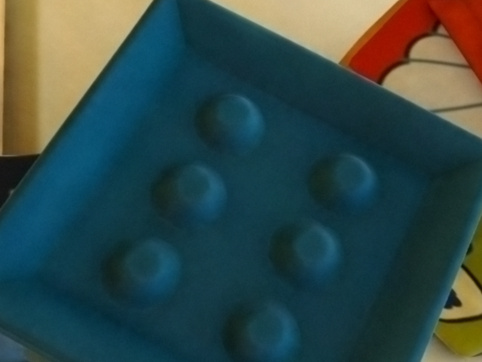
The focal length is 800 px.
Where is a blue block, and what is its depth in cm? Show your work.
Position in the image: (316, 201)
Edges: (38, 156), (424, 353)
Size in pixels = sqrt((424 - 38)**2 + (353 - 156)**2) = 433 px
Real size ~ 5.4 cm
Distance from the camera = focal length * real size / size in pixels = 800 * 5.4 / 433 = 10.0 cm
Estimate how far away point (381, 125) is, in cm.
11.3
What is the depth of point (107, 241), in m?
0.101
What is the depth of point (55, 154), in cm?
10.1
